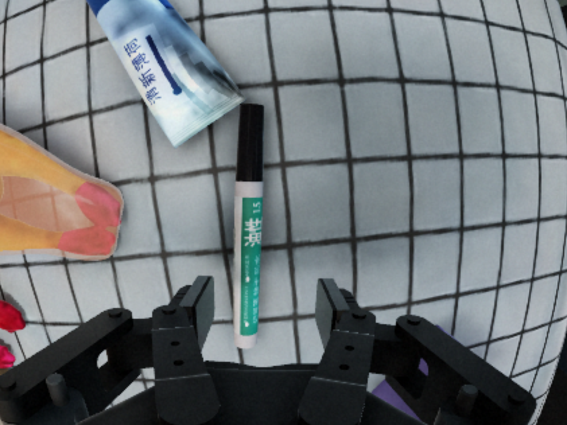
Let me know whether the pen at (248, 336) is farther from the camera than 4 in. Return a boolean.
true

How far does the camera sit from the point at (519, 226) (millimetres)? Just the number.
201

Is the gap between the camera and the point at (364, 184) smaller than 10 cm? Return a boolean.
false

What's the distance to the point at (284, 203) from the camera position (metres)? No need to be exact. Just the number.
0.19

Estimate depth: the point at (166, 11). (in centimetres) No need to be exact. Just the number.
15

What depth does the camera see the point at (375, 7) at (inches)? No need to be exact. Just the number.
7

